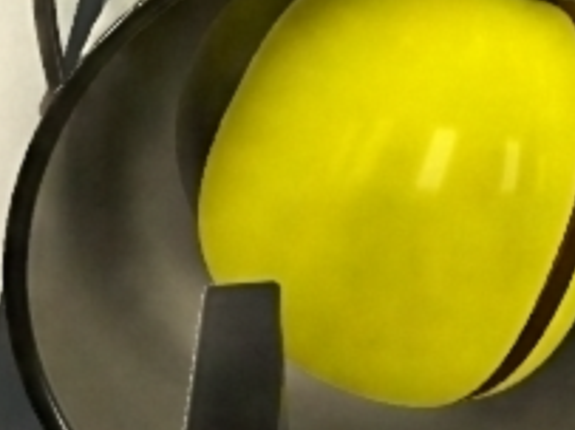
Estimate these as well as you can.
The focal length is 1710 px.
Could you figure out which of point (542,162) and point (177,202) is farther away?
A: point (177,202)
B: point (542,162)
A
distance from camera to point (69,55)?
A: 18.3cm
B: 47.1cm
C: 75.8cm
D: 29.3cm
D
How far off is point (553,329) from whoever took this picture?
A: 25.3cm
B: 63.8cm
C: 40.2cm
A
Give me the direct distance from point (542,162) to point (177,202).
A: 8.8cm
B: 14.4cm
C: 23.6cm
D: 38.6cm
A
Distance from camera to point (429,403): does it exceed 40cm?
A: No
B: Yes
A
